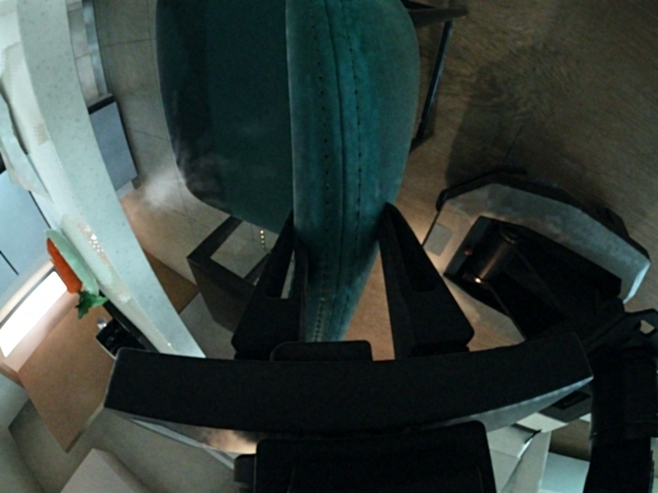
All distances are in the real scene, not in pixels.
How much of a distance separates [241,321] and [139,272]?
0.304m

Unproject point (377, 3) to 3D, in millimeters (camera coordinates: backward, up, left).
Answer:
(-103, 109, -22)

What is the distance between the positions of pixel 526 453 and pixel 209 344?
1.255 meters

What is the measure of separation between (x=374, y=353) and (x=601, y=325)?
71.76 inches

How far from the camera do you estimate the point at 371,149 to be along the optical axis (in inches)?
3.37

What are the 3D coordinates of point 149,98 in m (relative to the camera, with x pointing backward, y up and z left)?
(-1.339, 0.828, 1.006)

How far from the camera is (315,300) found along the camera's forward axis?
0.114 metres

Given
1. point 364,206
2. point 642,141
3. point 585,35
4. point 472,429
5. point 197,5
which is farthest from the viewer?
point 642,141

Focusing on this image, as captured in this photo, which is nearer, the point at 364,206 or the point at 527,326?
the point at 364,206

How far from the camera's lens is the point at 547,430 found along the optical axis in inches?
12.75

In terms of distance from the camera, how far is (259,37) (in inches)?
10.43

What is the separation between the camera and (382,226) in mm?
114

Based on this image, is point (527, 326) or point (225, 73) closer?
point (225, 73)

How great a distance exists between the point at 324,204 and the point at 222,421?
0.064 m

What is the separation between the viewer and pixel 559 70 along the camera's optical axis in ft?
1.746

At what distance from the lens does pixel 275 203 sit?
0.429m

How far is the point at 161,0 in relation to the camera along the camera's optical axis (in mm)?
275

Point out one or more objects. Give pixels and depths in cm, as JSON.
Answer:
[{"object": "pale green plate", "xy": [79, 271], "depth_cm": 43.0}]
